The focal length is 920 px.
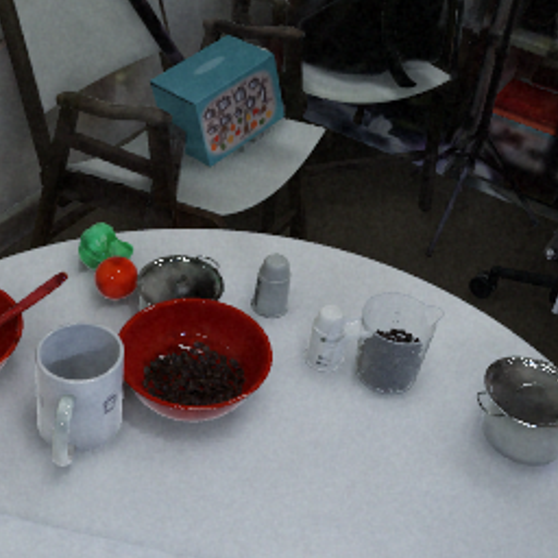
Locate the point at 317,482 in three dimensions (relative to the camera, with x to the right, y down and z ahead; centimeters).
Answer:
(3.8, 19.9, 93.3)

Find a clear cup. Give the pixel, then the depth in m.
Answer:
[382,373], 1.007 m

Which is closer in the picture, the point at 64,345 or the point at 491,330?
the point at 64,345

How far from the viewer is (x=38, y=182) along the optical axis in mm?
2294

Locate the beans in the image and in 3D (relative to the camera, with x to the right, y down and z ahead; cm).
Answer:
(212, 375), at (-7.0, 10.2, 100.3)

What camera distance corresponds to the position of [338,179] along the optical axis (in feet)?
8.876

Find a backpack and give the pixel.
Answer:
(358, 40)

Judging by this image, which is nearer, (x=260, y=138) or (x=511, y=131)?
(x=260, y=138)

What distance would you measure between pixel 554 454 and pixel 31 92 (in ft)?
4.172

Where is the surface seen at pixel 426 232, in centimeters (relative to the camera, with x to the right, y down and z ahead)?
(40.9, -13.1, 255.5)

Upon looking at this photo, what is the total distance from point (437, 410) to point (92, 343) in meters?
0.377

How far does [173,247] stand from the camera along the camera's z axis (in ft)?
3.893

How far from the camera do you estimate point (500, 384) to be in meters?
0.966

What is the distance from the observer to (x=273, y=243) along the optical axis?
1.218 metres

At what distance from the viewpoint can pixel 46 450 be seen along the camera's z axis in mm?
926

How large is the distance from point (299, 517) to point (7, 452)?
0.940ft

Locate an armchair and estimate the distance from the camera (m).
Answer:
(77, 44), 1.929 m

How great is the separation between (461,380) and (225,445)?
0.944 ft

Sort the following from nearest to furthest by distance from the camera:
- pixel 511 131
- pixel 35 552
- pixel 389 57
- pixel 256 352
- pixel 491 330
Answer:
pixel 35 552
pixel 256 352
pixel 491 330
pixel 389 57
pixel 511 131

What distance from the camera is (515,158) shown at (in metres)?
2.647

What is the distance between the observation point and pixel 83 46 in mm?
1948
